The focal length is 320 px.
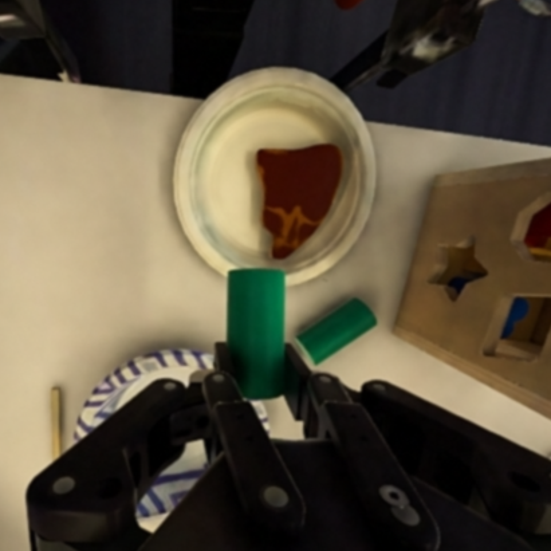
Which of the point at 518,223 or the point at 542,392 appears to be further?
the point at 518,223

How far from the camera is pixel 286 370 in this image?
15.3cm

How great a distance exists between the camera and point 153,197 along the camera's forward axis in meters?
0.221

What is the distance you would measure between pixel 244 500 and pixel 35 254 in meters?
0.226

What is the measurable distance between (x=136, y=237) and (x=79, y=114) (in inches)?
3.57

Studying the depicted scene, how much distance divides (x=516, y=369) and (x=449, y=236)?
0.332 feet

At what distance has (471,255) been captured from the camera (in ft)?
1.016

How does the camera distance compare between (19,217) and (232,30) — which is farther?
(232,30)

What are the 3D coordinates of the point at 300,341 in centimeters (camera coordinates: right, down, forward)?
(1.1, 5.5, 26.6)

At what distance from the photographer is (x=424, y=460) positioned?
11.2 cm

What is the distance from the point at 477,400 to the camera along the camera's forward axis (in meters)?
0.367

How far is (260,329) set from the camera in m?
0.146

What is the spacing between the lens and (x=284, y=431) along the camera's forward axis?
29.8 cm

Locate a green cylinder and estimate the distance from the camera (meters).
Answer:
(246, 333), 0.146 meters

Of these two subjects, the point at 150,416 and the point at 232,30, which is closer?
the point at 150,416

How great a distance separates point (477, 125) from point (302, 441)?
1.382m

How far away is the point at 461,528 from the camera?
0.246 feet

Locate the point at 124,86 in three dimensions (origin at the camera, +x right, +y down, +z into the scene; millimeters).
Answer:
(-443, -519, 813)
